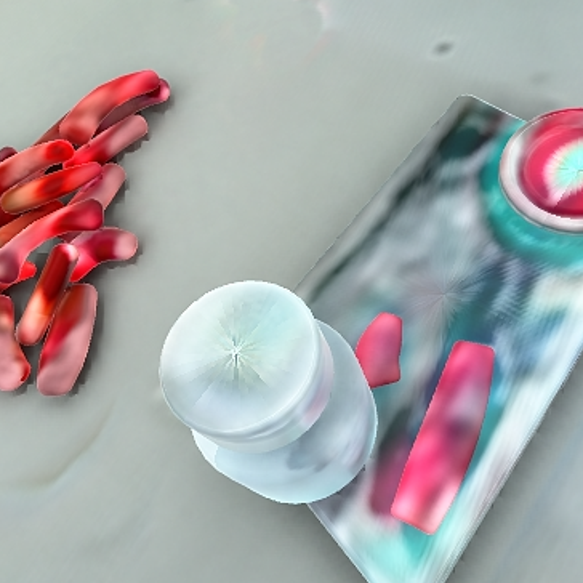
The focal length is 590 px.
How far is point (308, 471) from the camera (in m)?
0.097
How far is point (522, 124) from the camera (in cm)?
14.9
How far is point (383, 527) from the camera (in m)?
0.112
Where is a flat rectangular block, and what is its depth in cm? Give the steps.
Position in the image: (508, 255)
Edge pixels: (321, 254), (557, 396)
Size in pixels = √((557 - 321)² + (396 - 254)²) = 275 px
Real size ≈ 6.2 cm
Depth = focal length × real size / size in pixels = 590 × 6.2 / 275 = 13.3 cm
